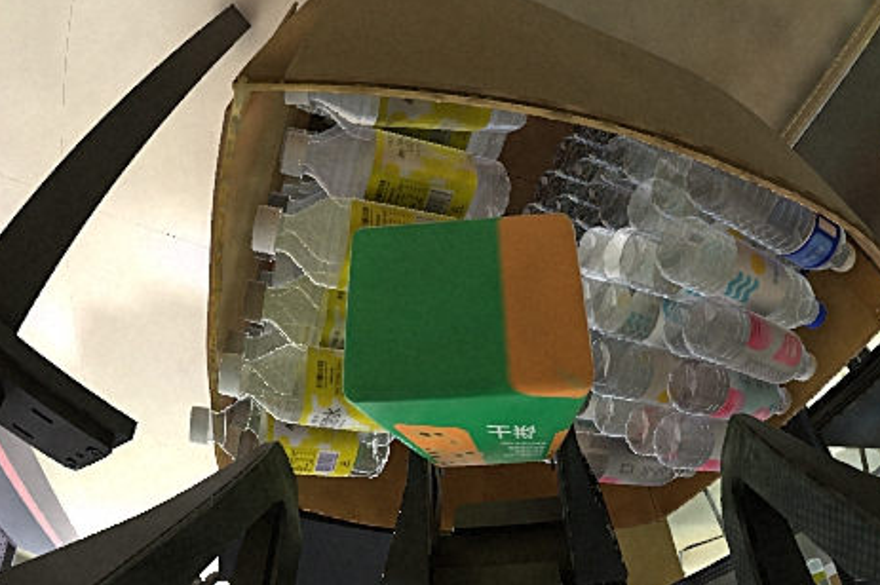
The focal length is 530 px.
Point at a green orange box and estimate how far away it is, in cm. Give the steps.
Location: (498, 335)
Edge pixels: (344, 351), (589, 334)
Size in pixels = sqrt((589 - 344)^2 + (351 - 334)^2) = 246 px
Actual size ≈ 5.1 cm
Distance = focal length * actual size / size in pixels = 530 * 5.1 / 246 = 11.0 cm
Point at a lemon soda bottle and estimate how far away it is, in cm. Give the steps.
Location: (384, 162)
Edge pixels: (285, 149), (508, 191)
Size in pixels = sqrt((508 - 285)^2 + (191 - 149)^2) = 227 px
Actual size ≈ 16.4 cm
Distance = focal length * actual size / size in pixels = 530 * 16.4 / 227 = 38.3 cm
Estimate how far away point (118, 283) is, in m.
0.852
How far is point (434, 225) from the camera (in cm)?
12.1
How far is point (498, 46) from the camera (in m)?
0.305
